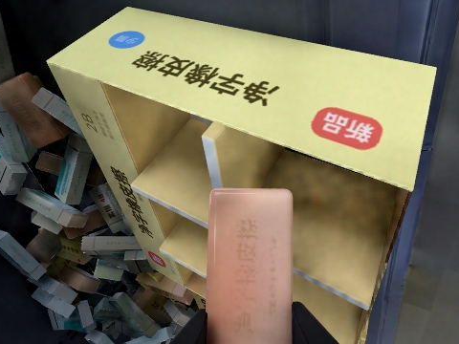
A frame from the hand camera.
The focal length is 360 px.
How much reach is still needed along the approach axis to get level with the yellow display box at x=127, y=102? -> 7.9 cm
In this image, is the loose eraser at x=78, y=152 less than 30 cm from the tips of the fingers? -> Yes
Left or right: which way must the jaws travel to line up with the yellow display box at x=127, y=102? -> Left
